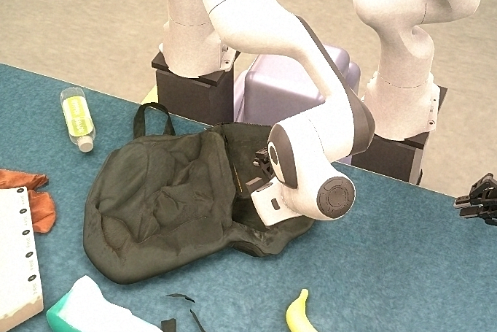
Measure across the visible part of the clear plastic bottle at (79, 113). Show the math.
Physical span ~ 5.3 cm
Edge pixels: (65, 118), (89, 111)
Apparent span = sqrt((89 - 65)**2 + (118 - 111)**2) = 25 px
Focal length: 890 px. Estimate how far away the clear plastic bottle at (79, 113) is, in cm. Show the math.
Distance from the camera = focal length * physical span / apparent span = 890 * 5.3 / 25 = 188.7 cm
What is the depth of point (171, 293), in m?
1.682
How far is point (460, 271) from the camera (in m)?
1.743
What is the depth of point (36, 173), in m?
1.878
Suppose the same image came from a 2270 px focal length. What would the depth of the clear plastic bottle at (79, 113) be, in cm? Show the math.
Distance from the camera = focal length * physical span / apparent span = 2270 * 5.3 / 25 = 481.2 cm
